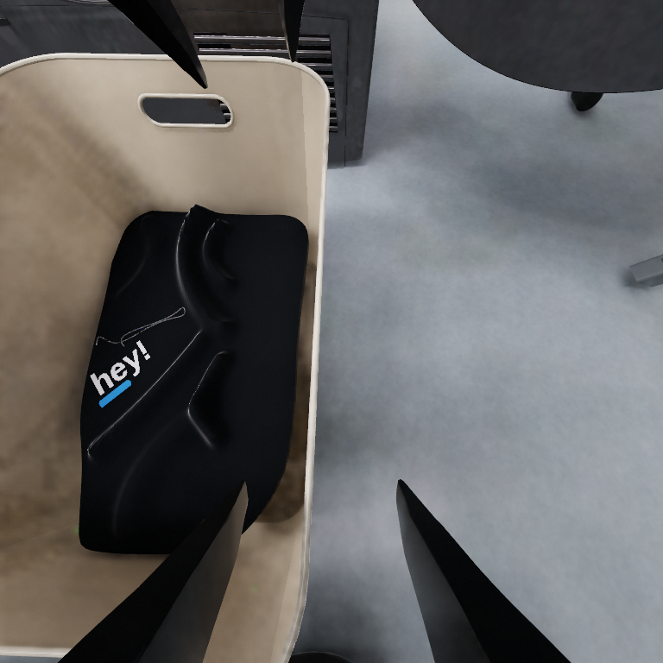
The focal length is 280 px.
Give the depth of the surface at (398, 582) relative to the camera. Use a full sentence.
The z-distance from the camera to the surface at (398, 582) is 28.0 centimeters.
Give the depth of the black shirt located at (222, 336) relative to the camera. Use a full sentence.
The z-distance from the camera to the black shirt located at (222, 336) is 26.4 centimeters.
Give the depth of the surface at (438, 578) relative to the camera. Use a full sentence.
The z-distance from the camera to the surface at (438, 578) is 6.6 centimeters.
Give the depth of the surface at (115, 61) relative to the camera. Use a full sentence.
The z-distance from the camera to the surface at (115, 61) is 21.5 centimeters.
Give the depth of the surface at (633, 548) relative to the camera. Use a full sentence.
The z-distance from the camera to the surface at (633, 548) is 29.0 centimeters.
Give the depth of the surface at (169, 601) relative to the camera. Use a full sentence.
The z-distance from the camera to the surface at (169, 601) is 5.9 centimeters.
